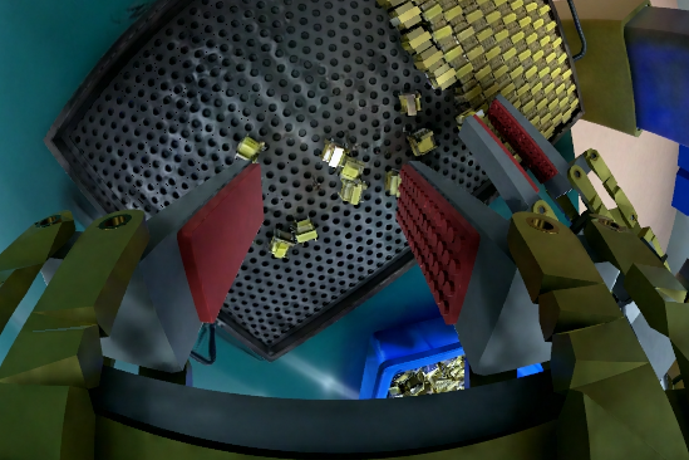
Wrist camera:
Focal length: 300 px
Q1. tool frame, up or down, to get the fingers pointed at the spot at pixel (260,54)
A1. In the end effector's frame, pointing straight at the spot at pixel (260,54) requires the gripper to move up.

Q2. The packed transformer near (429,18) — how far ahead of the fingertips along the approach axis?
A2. 100 millimetres forward.

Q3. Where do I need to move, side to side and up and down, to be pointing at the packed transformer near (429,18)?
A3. Adjust 66 millimetres right and 93 millimetres up.

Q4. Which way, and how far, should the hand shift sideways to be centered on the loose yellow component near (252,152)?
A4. It comes to 47 millimetres left.

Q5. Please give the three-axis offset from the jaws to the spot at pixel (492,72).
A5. Move the gripper 125 millimetres right, 63 millimetres up and 117 millimetres forward.

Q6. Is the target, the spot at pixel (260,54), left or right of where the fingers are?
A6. Pretty sure it's left.

